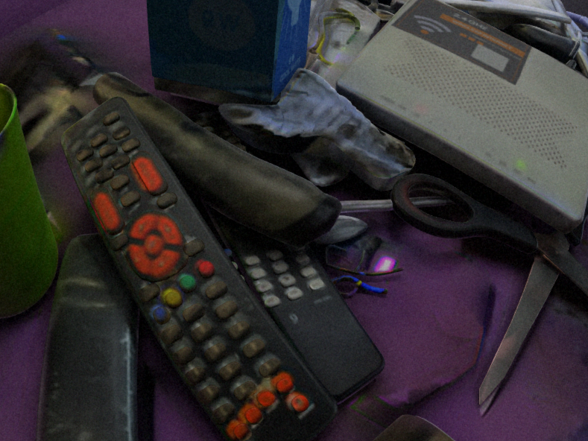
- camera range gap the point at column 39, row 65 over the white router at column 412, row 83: 8.4 centimetres.
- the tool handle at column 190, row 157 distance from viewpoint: 19.6 centimetres.
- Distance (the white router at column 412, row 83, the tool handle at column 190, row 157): 14.4 centimetres.
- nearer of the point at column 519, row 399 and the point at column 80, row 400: The point at column 80, row 400.
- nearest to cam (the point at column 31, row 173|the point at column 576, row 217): The point at column 31, row 173.
